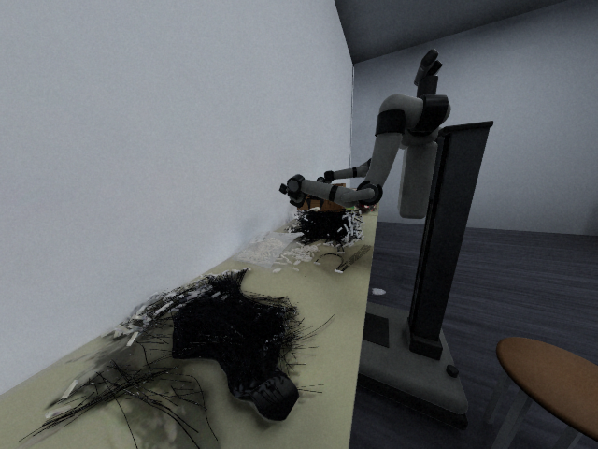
hey which is further back, point (477, 442) or point (556, 406)
Answer in JSON. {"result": "point (477, 442)"}
Okay, point (530, 319) versus point (450, 237): which one's closer to the camera? Answer in JSON. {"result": "point (450, 237)"}
Work out how far point (430, 277) is from the camera's viewpoint. (in centimeters) Answer in JSON. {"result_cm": 77}
Please tell me whether point (276, 324) or point (372, 179) is farther from the camera. Answer in JSON. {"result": "point (372, 179)"}
Now find how far point (530, 319) is from point (477, 442). (in centimeters) Answer in JSON. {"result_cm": 108}
Kindly provide the distance between point (556, 406) and point (430, 277). (in centimeters) Answer in JSON. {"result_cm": 41}
